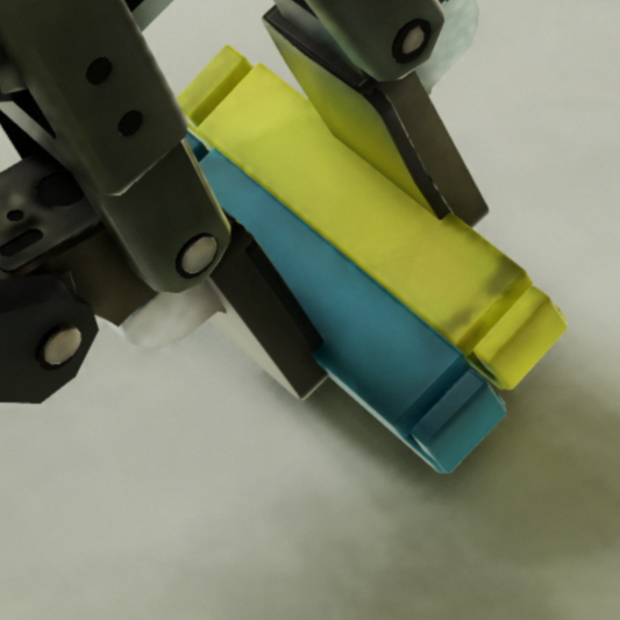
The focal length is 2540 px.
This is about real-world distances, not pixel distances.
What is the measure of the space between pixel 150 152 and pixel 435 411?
6.2 centimetres

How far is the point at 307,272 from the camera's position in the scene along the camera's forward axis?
32.6cm

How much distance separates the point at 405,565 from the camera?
0.31 m

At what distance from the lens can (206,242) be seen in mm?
287

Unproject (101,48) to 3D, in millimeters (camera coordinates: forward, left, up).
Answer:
(252, 21, 26)

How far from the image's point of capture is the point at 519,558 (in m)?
0.31

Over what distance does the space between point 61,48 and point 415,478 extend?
0.318 feet

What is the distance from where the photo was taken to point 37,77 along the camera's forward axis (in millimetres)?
250

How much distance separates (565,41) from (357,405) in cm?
9.9

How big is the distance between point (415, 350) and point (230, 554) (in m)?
0.03

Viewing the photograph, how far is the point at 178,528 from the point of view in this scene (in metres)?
0.31

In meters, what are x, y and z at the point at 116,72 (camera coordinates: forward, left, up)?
(0.256, 0.019, 0.024)

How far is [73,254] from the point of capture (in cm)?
28.3

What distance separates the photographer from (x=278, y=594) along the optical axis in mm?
306
